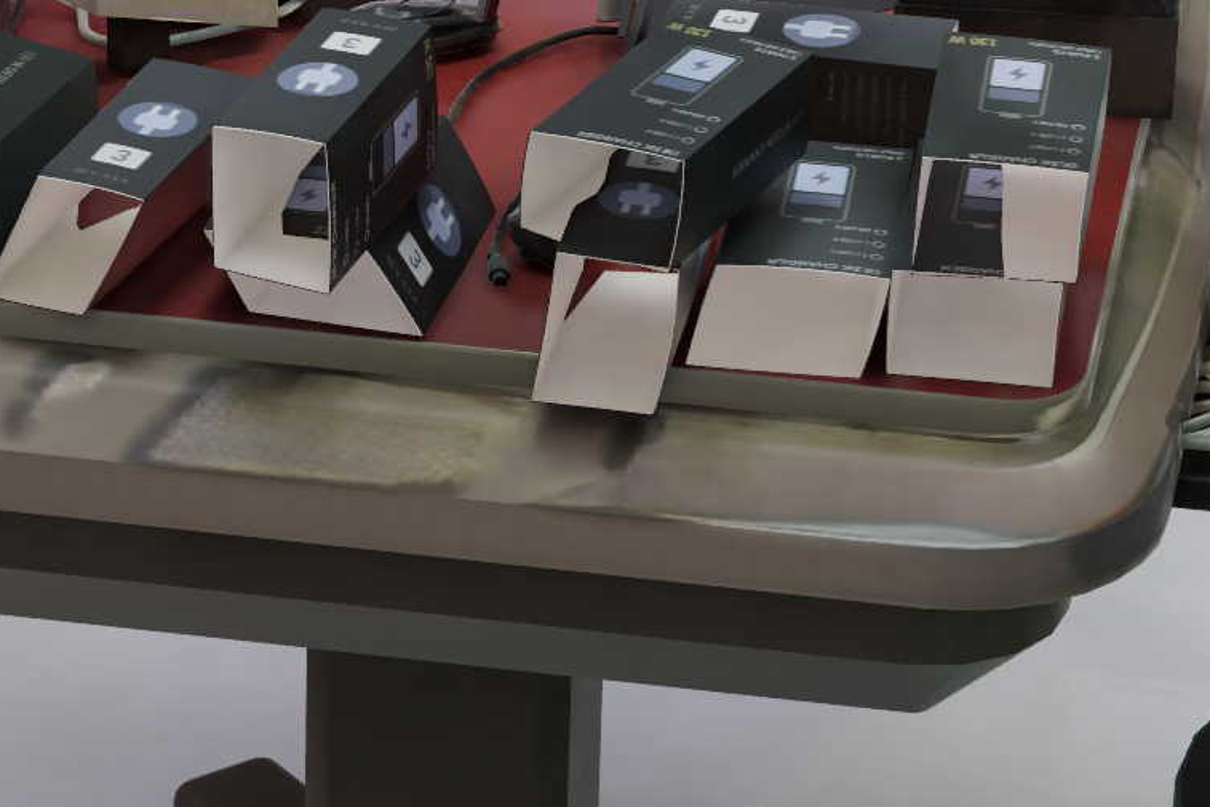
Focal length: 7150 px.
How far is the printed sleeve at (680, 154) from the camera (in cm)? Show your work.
True size ≈ 11.7 cm
Endpoints: (608, 68), (732, 217)
Size in the image = √((732 - 608)² + (217 - 68)²) = 194 px
Depth = focal length · true size / size in the image = 7150 · 11.7 / 194 = 431.2 cm
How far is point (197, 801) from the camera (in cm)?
513.3
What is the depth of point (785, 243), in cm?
427.2
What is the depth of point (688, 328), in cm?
432.8
